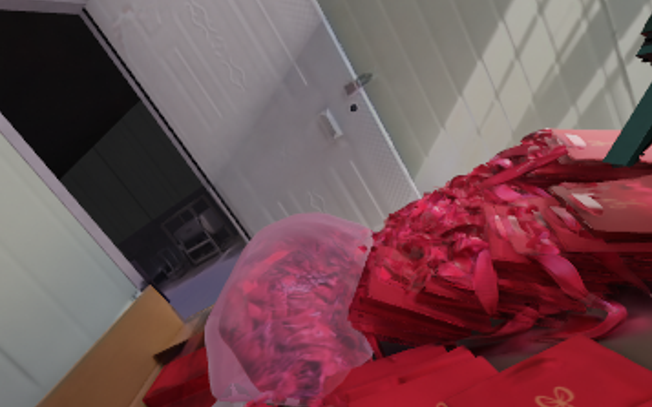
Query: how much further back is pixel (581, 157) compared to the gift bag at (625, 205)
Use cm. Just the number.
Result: 9.1
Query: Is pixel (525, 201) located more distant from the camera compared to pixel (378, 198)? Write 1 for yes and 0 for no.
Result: 0
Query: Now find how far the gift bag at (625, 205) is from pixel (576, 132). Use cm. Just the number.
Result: 22.7
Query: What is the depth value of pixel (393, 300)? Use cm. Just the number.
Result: 43.2
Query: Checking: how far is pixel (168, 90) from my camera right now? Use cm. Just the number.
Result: 171.0
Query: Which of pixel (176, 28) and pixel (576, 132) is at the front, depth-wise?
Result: pixel (576, 132)
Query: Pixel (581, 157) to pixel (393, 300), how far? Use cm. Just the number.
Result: 31.1
